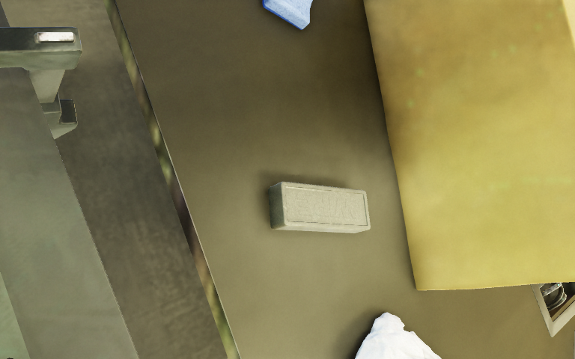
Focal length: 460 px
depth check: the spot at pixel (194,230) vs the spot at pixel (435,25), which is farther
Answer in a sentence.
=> Of the spot at pixel (194,230) and the spot at pixel (435,25), the one with the larger depth is the spot at pixel (435,25).
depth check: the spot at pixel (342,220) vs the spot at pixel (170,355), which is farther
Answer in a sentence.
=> Of the spot at pixel (342,220) and the spot at pixel (170,355), the one with the larger depth is the spot at pixel (170,355).
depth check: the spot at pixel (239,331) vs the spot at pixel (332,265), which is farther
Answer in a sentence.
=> Of the spot at pixel (239,331) and the spot at pixel (332,265), the one with the larger depth is the spot at pixel (332,265).
